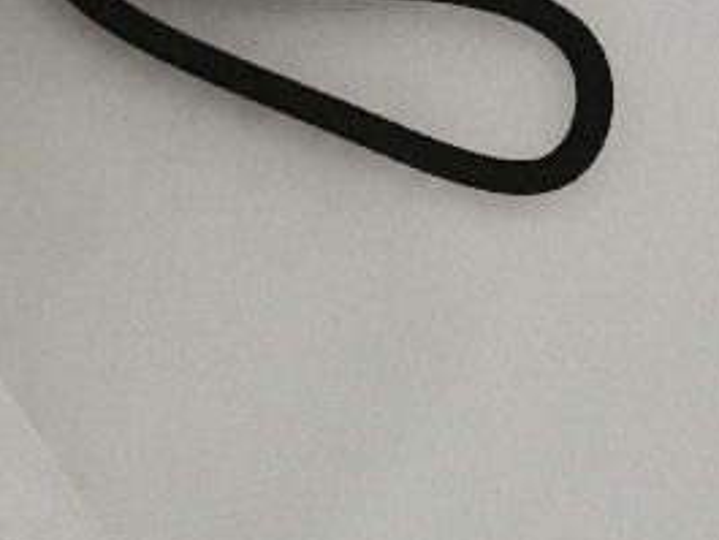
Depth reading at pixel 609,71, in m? 0.371 m
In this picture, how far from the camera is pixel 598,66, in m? 0.371 m
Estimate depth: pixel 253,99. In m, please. 0.369 m
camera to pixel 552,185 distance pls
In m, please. 0.366 m
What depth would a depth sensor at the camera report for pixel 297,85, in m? 0.369 m
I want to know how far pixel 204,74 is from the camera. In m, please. 0.369 m
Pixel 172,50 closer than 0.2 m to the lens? no
